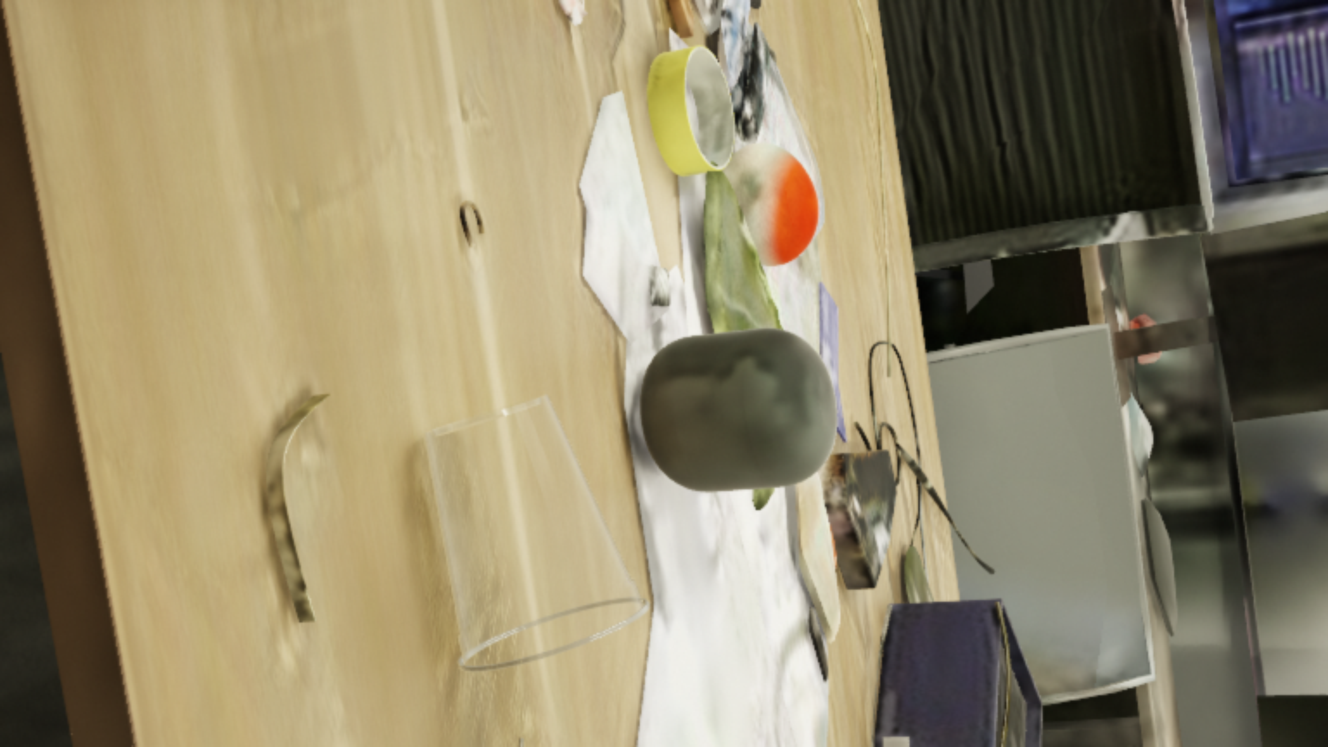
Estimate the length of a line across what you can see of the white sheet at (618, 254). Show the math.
Real span ~ 12.6 cm
Edges: (593, 132), (636, 340)
Span in the image = sqrt((636 - 593)**2 + (340 - 132)**2) = 212 px
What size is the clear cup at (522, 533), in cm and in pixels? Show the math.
Real span ~ 10.8 cm
Edges: (485, 411), (560, 653)
Span in the image = sqrt((560 - 485)**2 + (653 - 411)**2) = 253 px
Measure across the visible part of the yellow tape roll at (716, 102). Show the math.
Real span ~ 8.0 cm
Edges: (678, 50), (703, 172)
Span in the image = sqrt((703 - 678)**2 + (172 - 50)**2) = 125 px
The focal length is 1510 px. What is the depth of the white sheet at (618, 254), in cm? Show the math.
Distance from the camera = focal length * real span / span in the image = 1510 * 12.6 / 212 = 89.7 cm
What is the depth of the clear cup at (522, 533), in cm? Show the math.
Distance from the camera = focal length * real span / span in the image = 1510 * 10.8 / 253 = 64.5 cm
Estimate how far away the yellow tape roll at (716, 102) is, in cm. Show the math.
Distance from the camera = focal length * real span / span in the image = 1510 * 8.0 / 125 = 96.6 cm
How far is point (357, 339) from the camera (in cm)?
64.4
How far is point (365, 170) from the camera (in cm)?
66.4
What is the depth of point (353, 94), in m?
0.662
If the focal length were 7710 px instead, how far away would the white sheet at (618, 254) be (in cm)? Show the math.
Distance from the camera = focal length * real span / span in the image = 7710 * 12.6 / 212 = 458.2 cm
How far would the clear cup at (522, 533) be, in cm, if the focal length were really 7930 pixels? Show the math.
Distance from the camera = focal length * real span / span in the image = 7930 * 10.8 / 253 = 338.5 cm
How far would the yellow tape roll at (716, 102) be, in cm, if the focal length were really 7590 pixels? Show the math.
Distance from the camera = focal length * real span / span in the image = 7590 * 8.0 / 125 = 485.8 cm
